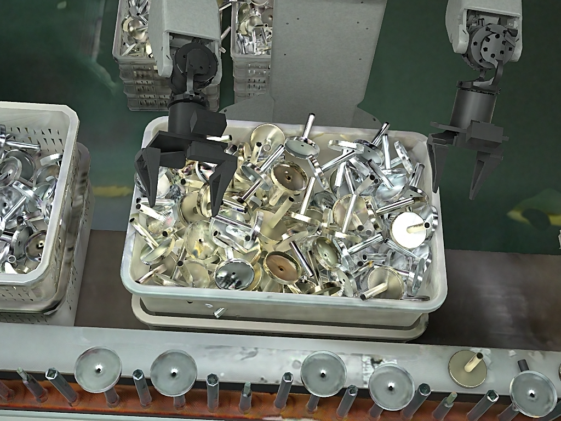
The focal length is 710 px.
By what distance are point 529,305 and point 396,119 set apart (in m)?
1.16

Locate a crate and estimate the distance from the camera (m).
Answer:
[79,235], 1.389 m

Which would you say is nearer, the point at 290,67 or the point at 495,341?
the point at 290,67

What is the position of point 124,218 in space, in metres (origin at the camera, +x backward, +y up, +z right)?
(-2.254, -0.025, -0.493)

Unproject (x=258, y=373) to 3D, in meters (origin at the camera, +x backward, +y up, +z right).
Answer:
(-1.188, -0.271, -0.037)

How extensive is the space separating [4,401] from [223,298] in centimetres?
37.8

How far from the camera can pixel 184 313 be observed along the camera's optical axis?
49.44 inches

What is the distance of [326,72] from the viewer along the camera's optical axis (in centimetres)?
131.4

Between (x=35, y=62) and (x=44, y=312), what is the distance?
1563mm

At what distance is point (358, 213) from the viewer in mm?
1234

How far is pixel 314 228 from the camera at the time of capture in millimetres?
1316

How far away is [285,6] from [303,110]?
0.908 ft

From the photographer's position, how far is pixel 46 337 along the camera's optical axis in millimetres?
1200

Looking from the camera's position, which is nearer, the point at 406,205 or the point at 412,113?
the point at 406,205

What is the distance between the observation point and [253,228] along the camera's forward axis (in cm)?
114.3

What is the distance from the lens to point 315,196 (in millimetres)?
1352

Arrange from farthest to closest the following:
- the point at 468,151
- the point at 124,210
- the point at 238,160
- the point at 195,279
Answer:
the point at 468,151
the point at 124,210
the point at 238,160
the point at 195,279

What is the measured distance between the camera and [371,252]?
1.31 meters
